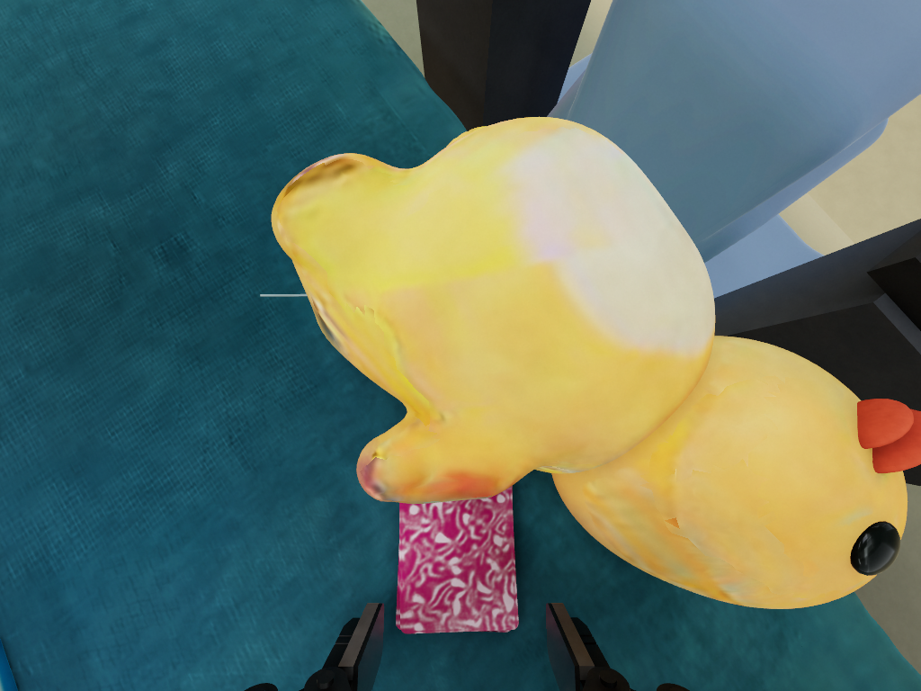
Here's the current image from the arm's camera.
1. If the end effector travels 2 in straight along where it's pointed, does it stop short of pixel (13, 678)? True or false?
False.
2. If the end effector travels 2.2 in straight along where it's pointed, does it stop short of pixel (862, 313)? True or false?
False.
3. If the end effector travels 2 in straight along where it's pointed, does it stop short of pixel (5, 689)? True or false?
False.
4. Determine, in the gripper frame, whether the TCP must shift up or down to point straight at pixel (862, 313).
Shift up.
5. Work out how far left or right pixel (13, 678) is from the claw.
It's 21.6 cm to the left.
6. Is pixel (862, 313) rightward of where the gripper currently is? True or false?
True.
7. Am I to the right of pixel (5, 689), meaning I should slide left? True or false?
True.
